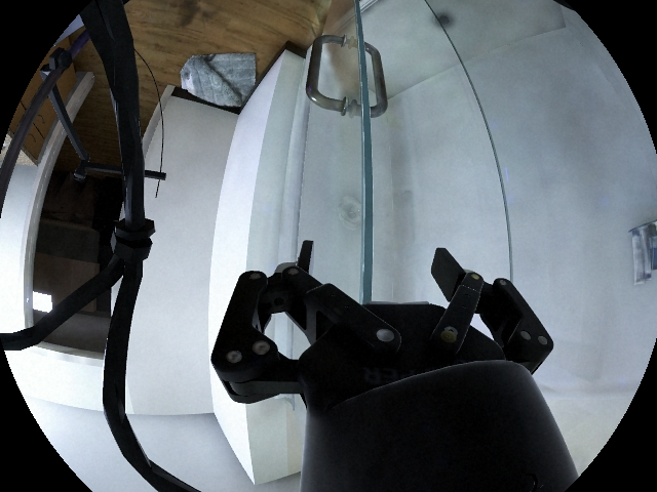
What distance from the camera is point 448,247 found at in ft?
3.642

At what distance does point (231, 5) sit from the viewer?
2.356 feet

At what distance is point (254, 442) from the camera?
28.58 inches

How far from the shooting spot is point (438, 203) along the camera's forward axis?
3.869 ft

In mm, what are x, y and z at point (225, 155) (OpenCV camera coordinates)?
(-775, -682, 1559)

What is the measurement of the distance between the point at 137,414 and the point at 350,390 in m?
1.911

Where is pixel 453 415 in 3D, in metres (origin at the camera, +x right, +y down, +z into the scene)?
(0.022, 0.029, 0.029)

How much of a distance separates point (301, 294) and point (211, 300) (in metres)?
1.455

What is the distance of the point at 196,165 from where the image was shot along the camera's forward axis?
55.83 inches

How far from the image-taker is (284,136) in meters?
0.985

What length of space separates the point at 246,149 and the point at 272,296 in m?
1.213

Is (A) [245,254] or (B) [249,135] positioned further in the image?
(B) [249,135]

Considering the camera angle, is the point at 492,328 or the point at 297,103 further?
the point at 297,103

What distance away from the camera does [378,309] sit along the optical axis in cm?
9.5

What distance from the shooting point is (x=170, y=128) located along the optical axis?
1.287 metres

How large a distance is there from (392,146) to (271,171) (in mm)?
959

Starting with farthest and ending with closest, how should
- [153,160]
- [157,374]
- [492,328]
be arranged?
[153,160] → [157,374] → [492,328]
